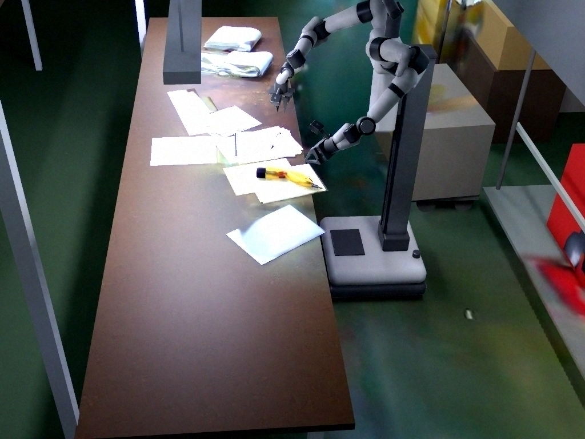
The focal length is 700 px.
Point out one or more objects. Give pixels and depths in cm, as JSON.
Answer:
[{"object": "pale blue paper", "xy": [281, 230], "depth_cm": 253.5}, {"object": "white printed sheet", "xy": [261, 143], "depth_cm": 298.7}]

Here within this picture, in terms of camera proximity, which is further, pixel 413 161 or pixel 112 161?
pixel 112 161

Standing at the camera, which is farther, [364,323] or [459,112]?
[459,112]

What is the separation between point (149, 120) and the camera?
10.258 ft

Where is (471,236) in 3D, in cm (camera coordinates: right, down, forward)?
(99.5, 9.4, 387.3)

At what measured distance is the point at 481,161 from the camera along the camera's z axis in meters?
3.782

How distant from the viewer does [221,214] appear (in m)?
2.604

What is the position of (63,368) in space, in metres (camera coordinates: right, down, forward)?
(-0.566, 0.369, 1.721)

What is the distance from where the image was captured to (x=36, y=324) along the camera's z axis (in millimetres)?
1616

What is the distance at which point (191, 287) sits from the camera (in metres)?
2.289

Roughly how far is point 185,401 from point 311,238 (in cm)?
80.8

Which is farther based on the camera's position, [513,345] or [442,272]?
[442,272]

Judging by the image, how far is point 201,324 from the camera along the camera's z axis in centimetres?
215.9

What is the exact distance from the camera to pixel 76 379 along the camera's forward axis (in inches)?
118.43

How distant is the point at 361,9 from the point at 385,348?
4.936ft

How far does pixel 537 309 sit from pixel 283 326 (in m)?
1.777

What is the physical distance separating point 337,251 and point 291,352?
1382 millimetres

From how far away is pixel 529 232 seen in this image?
3615mm
